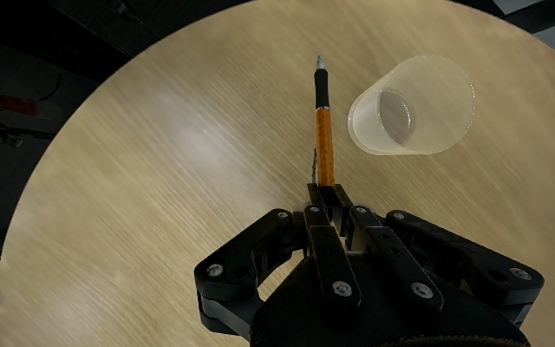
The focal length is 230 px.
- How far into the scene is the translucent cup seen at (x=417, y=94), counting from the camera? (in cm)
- around 24.8 cm
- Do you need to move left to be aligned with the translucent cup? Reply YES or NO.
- NO
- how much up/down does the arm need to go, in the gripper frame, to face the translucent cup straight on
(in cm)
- 6.8 cm up
